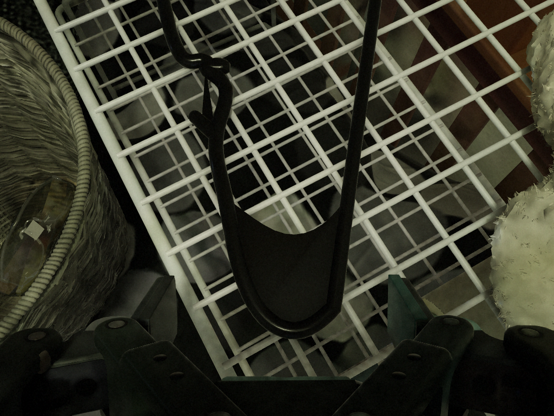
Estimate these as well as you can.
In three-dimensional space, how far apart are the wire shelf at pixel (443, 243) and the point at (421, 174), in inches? around 18.5 inches
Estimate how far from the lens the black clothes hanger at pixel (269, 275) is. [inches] around 8.7 inches
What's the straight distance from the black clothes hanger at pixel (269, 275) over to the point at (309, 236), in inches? around 0.9 inches
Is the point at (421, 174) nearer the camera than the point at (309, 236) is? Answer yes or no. no
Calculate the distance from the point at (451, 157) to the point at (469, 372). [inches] around 25.3 inches
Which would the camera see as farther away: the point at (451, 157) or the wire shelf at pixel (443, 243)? the point at (451, 157)
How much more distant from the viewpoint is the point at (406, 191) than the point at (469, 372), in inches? around 4.0 inches
